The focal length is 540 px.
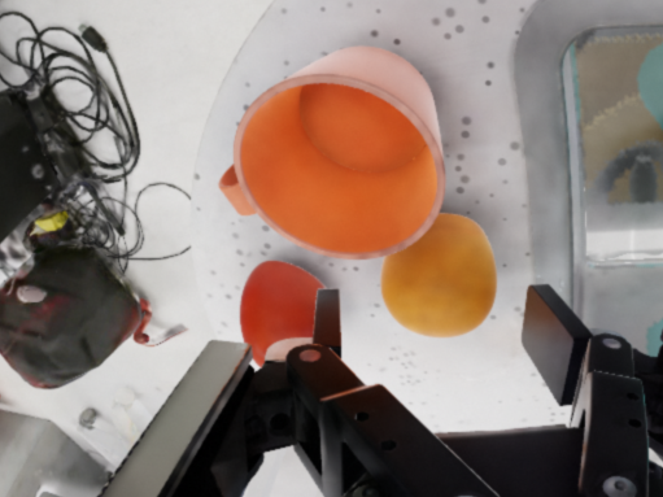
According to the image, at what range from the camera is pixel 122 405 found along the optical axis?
1.57 meters

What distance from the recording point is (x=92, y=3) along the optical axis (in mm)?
771

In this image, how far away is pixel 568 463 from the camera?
0.276 ft

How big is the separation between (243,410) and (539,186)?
124 mm

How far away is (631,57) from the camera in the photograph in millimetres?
194

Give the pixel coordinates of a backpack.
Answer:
(83, 295)

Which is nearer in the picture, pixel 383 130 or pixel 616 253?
pixel 383 130

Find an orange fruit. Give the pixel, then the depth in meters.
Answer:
(426, 293), 0.170 meters

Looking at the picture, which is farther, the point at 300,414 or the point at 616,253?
the point at 616,253

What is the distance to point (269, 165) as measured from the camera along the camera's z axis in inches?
6.42

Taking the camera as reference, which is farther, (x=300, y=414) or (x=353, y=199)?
(x=353, y=199)

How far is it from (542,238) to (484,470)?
0.400ft

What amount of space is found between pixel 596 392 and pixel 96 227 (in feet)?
3.91

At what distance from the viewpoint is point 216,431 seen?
0.316 ft

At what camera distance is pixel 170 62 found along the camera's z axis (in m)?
0.82

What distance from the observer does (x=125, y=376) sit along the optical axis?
1.57 metres

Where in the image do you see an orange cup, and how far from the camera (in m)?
[348, 108], 0.171 m

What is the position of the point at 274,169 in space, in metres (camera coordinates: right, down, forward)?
(-0.017, -0.024, 0.165)

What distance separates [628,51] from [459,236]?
115 mm

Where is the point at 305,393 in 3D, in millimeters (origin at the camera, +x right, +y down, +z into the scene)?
(-5, 30, 109)
